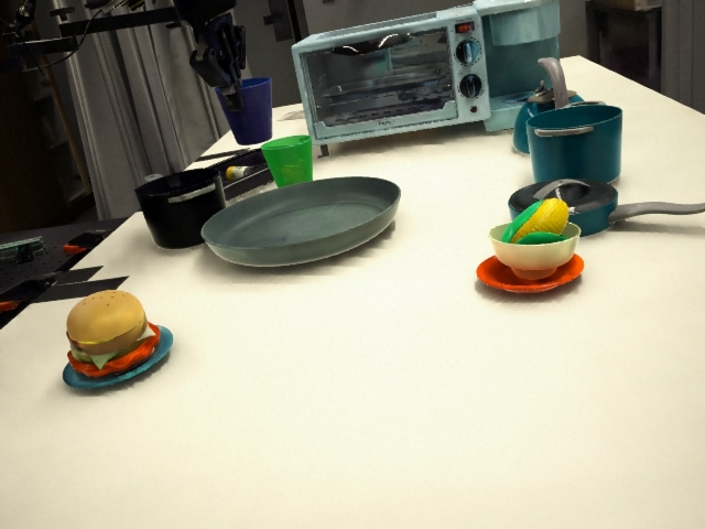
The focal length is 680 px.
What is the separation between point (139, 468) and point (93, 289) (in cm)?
40.3

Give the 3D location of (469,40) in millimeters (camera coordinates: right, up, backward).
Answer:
(191, 364, -1108)

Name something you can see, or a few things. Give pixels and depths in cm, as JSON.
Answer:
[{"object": "cream bowl", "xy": [534, 263], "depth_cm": 59.8}, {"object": "blue cup", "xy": [259, 111], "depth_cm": 92.0}, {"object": "grey plate", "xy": [367, 201], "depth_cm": 91.0}, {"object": "toy hamburger", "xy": [112, 308], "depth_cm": 58.4}, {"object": "black pot", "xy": [167, 200], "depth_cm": 86.1}]

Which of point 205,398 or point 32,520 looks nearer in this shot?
point 32,520

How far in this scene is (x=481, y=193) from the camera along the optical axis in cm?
88.8

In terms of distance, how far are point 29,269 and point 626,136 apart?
923 mm

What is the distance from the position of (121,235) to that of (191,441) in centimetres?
59.8

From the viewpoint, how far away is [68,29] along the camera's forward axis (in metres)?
1.217

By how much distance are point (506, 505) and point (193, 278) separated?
0.510m

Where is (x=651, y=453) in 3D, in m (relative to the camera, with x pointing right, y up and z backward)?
(0.173, -0.109, -0.394)

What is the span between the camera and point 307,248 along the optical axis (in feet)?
2.402

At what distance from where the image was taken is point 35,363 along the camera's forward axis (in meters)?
0.659

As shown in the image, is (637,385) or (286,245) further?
(286,245)

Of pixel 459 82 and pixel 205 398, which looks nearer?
pixel 205 398

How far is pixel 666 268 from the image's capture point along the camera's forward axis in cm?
60.1

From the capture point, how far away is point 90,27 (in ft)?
3.992

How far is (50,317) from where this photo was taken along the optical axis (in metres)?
0.761

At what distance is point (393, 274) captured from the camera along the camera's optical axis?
69.7 cm
